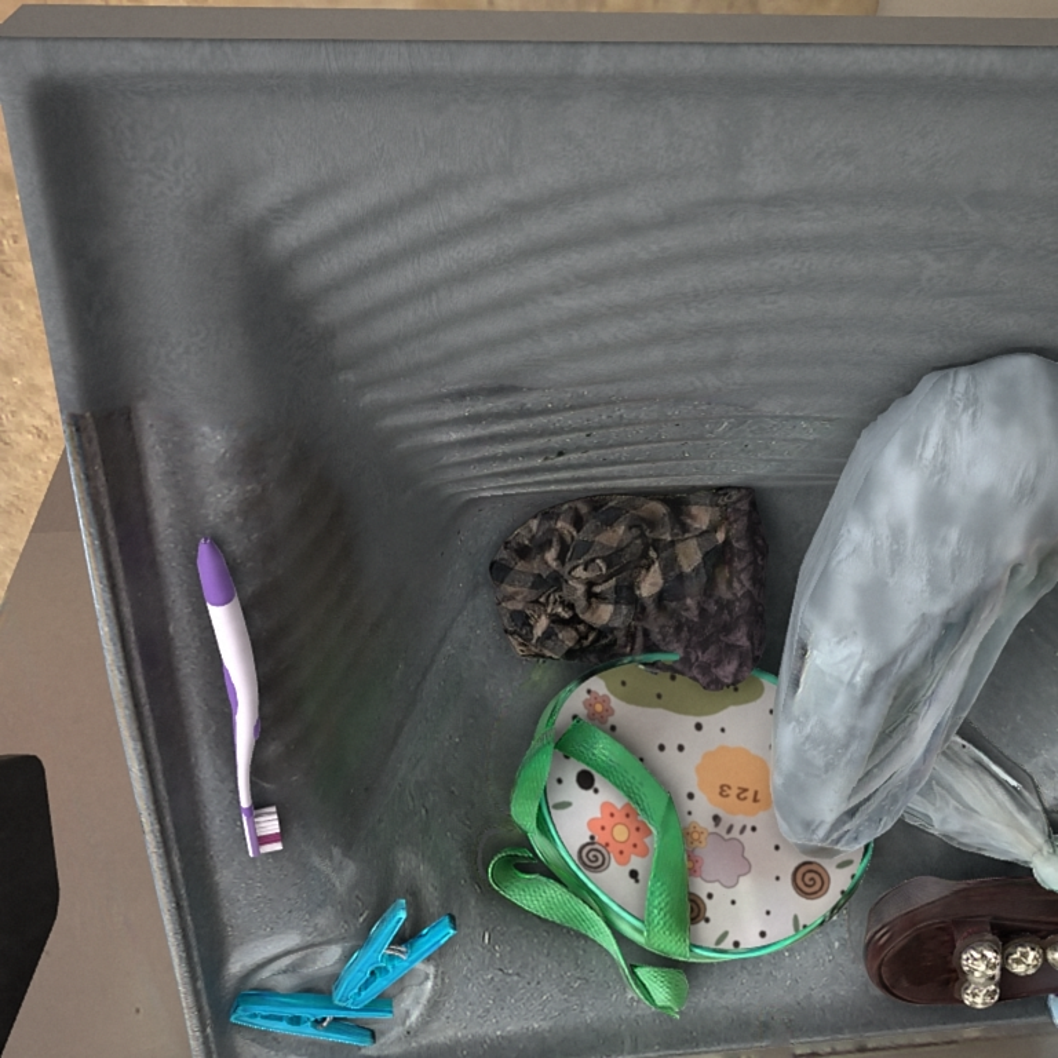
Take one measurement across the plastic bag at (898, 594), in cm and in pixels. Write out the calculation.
Real span ~ 10.8 cm
Opposite edges: (806, 553), (1005, 642)
Apparent span = sqrt((1005 - 806)**2 + (642 - 553)**2) = 218 px
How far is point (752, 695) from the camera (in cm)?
65.5
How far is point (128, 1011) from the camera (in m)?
0.67
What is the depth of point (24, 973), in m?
0.08
